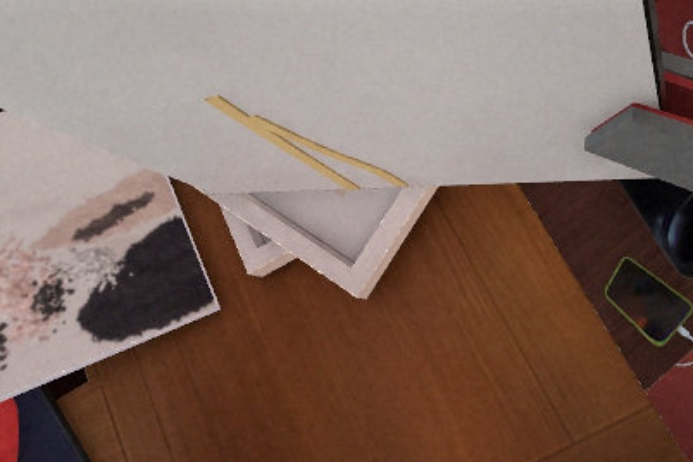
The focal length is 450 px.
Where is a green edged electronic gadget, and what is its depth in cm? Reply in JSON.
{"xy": [636, 302], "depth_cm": 61.5}
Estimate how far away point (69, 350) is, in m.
0.366
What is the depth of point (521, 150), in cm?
17.4
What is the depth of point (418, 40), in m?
0.121
